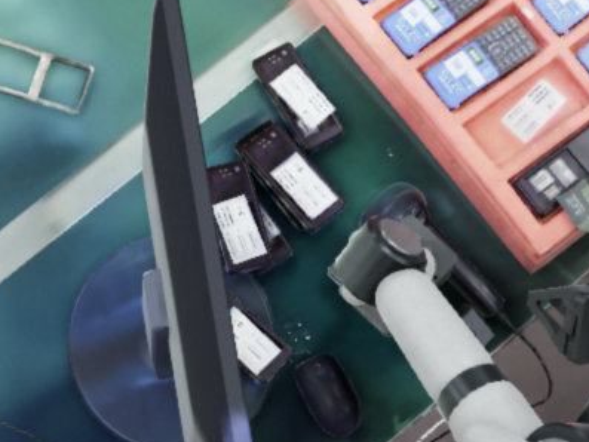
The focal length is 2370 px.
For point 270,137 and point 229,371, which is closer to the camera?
point 229,371

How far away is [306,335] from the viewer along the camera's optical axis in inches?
92.99

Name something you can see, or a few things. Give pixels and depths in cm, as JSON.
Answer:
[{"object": "monitor", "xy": [175, 353], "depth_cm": 215.2}, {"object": "black mouse", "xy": [343, 417], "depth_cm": 231.5}]

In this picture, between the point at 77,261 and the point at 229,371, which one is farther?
the point at 77,261

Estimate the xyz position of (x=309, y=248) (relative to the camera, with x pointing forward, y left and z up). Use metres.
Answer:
(2.388, -0.015, -0.028)

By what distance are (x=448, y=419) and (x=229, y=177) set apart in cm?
48.1

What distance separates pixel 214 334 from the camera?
79.31 inches

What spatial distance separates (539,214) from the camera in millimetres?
2324

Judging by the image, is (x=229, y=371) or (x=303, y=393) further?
(x=303, y=393)

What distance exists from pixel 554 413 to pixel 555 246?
84.3cm

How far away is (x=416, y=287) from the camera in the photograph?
2.045m

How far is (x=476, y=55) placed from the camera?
7.756 ft

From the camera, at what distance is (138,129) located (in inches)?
95.13

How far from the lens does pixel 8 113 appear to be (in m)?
2.422

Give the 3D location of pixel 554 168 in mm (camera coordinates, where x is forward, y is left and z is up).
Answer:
(2339, -256, 52)

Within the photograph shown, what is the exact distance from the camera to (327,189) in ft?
7.798

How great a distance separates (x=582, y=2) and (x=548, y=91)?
98 millimetres

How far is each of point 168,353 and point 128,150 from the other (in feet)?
0.794
